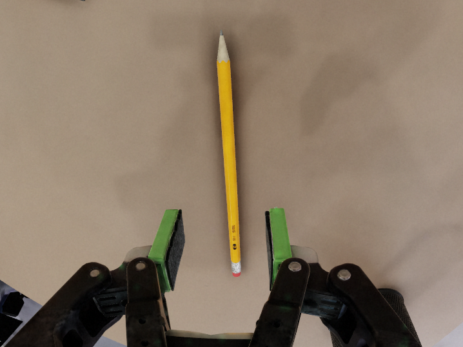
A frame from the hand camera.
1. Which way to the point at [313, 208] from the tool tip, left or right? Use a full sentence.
From the hand's current position, the point at [313, 208] is to the right.
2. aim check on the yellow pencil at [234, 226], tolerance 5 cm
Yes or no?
Yes.
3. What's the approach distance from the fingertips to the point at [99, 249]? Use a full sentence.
The remaining forward travel before the fingers are even with the point at [99, 249] is 4.9 cm.
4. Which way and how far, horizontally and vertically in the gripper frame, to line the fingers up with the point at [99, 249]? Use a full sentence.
To center the point at [99, 249] on the tool axis, the gripper moves 11.0 cm left and 7.8 cm down.
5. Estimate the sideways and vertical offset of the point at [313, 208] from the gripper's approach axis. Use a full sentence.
The alignment correction needed for the point at [313, 208] in the end effector's frame is 6.1 cm right and 2.5 cm down.
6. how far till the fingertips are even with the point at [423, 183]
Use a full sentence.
Measured along the approach axis, the fingertips are short of the point at [423, 183] by 4.8 cm.
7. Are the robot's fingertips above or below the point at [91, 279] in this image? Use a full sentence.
The robot's fingertips appear above the point at [91, 279] in the image.
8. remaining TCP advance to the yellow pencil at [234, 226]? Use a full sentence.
Only counting the approach direction, the yellow pencil at [234, 226] is forward of the fingertip plane by 4.2 cm.
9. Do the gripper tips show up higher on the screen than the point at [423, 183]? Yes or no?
No.
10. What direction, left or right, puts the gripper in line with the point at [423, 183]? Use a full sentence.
To grasp the point at [423, 183], the jaws have to slide right.
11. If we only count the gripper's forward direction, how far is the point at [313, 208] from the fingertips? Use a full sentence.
Measured along the approach axis, the fingertips are short of the point at [313, 208] by 4.9 cm.
